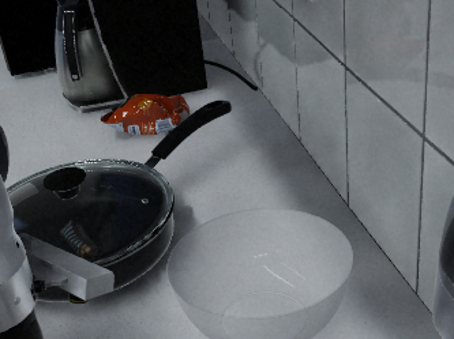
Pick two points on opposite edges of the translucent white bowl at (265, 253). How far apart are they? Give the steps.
Real span ~ 19.9 cm
Opposite edges: (169, 281), (348, 281)
Span in pixels = 348 - 169 = 179 px
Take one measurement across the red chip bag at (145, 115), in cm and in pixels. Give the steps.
Real span ~ 7.2 cm
Opposite edges: (145, 93), (145, 134)
Span in pixels = 134 - 93 = 41 px
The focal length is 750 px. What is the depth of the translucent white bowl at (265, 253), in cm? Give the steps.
Depth = focal length * real span / span in pixels = 750 * 19.9 / 179 = 83.4 cm
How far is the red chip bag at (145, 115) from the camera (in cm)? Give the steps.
Depth = focal length * real span / span in pixels = 750 * 7.2 / 41 = 131.7 cm
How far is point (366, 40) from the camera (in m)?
0.826
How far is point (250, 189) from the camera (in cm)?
110.9
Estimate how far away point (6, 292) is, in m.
0.627
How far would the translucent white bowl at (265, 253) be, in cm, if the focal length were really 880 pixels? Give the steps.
Depth = focal length * real span / span in pixels = 880 * 19.9 / 179 = 97.8 cm
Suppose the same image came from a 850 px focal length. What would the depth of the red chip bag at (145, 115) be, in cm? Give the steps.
Depth = focal length * real span / span in pixels = 850 * 7.2 / 41 = 149.3 cm
